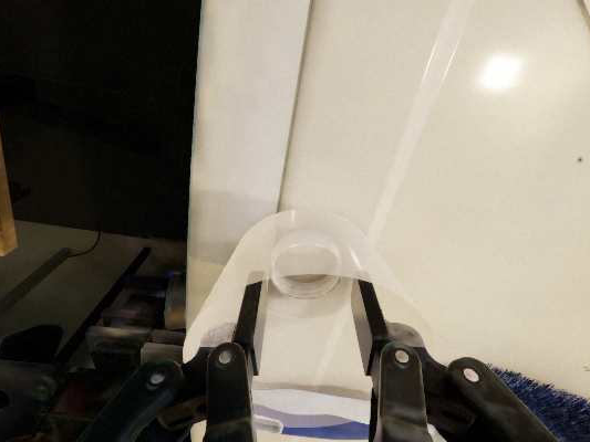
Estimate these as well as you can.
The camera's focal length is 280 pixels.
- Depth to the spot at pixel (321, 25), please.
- 9.1 centimetres
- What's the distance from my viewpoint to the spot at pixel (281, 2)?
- 8.9 centimetres
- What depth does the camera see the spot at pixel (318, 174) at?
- 11.6 centimetres
